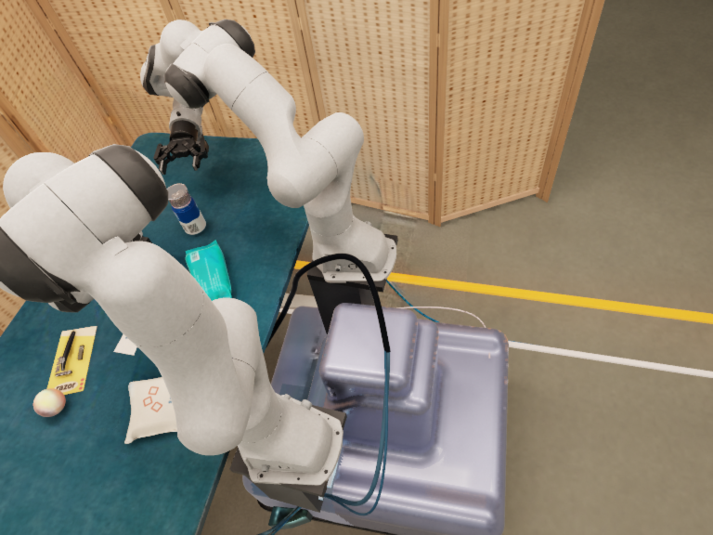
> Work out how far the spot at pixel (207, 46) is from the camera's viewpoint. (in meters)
1.08 meters.
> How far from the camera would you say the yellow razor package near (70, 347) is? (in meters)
1.28 meters.
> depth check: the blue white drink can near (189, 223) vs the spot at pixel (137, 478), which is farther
The blue white drink can near (189, 223).
